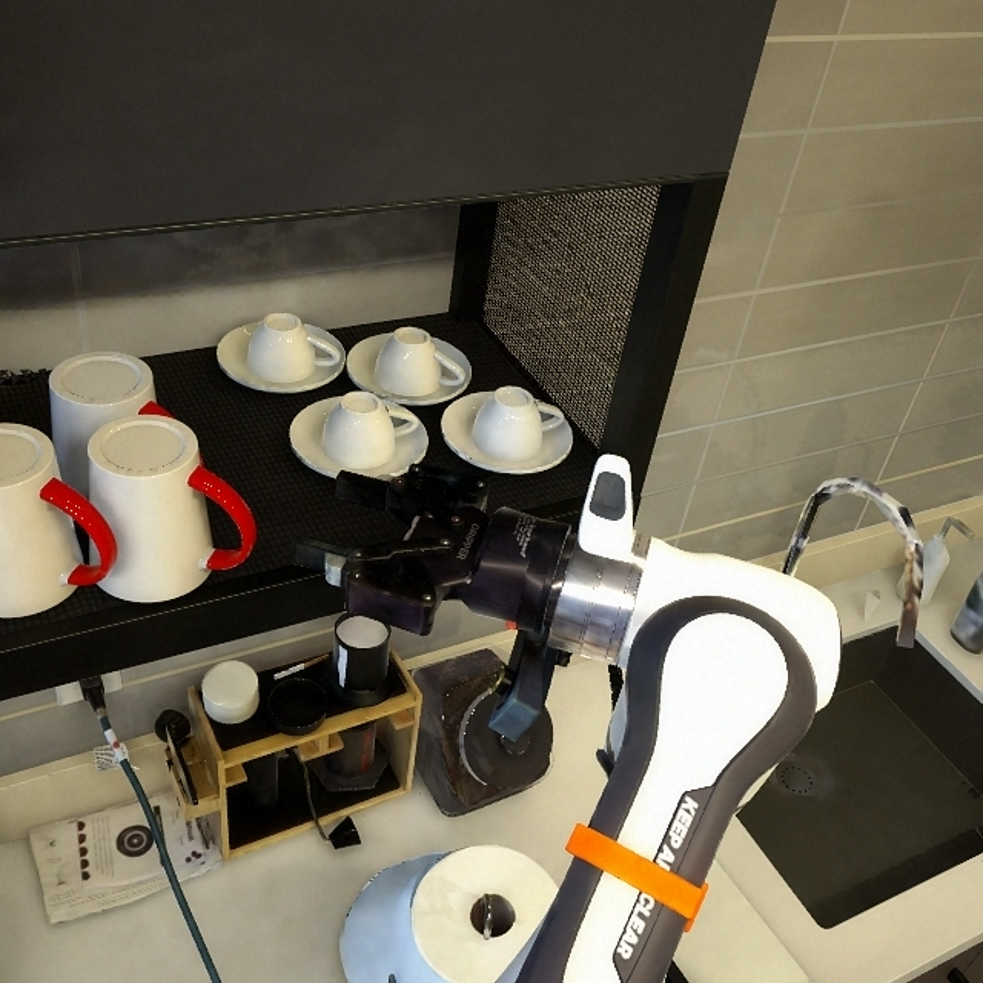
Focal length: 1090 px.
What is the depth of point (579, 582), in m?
0.678
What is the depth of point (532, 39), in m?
0.641
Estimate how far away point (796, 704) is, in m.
0.555
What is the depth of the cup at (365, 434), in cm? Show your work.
True span ≈ 6.1 cm
Edge pixels: (350, 468), (381, 402)
Span in pixels = √((381 - 350)² + (468 - 402)²) = 73 px
Depth = focal length · true span / span in pixels = 1090 · 6.1 / 73 = 91.1 cm
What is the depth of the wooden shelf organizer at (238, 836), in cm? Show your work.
True span ≈ 30.8 cm
Edge pixels: (173, 786), (422, 696)
Span in pixels = √((422 - 173)² + (786 - 696)²) = 265 px
Depth = focal length · true span / span in pixels = 1090 · 30.8 / 265 = 126.7 cm
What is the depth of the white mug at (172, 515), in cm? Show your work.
True span ≈ 13.0 cm
Edge pixels: (163, 416), (180, 595)
Span in pixels = √((180 - 163)² + (595 - 416)²) = 180 px
Depth = focal length · true span / span in pixels = 1090 · 13.0 / 180 = 78.7 cm
